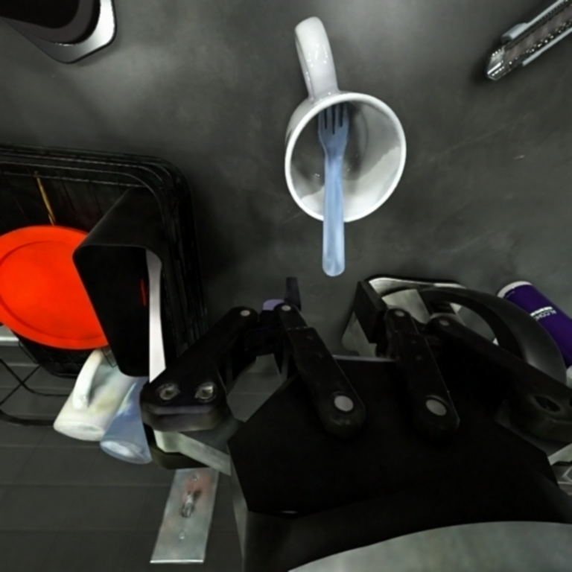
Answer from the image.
**Question:** From this vantage point, how far off is the black drying rack at (156, 193), in centimeters? Just the number.
**Answer:** 18.1

**Question:** The spot at (0, 342) and the blue plastic fork at (334, 214): which is further from the camera?
**Answer:** spot at (0, 342)

**Question:** Kindly provide the distance between the spot at (212, 312) and the spot at (459, 368). [centimeters] Just the number.
**Answer:** 36.8

**Question:** What depth would a depth sensor at the camera report for the spot at (459, 368), in centimeters? Just the number.
**Answer:** 11.7

**Question:** What's the camera's distance to the white utensil at (156, 362), in centimeters? Just the number.
**Answer:** 25.0

**Question:** Can you tell how far the box cutter at (513, 50) is from the camera, in centimeters? Just the number.
**Answer:** 21.8

